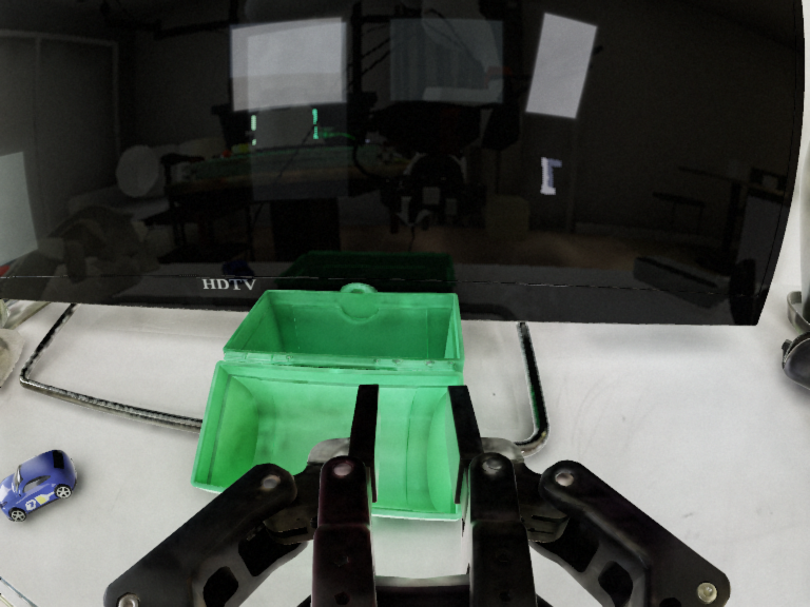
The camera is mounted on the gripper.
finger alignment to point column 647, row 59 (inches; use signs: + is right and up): [6, 6]
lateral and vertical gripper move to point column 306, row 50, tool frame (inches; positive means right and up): [-3, 6]
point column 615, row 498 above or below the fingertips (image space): below
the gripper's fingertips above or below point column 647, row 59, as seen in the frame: below
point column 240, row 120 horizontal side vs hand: left
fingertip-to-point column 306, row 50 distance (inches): 9
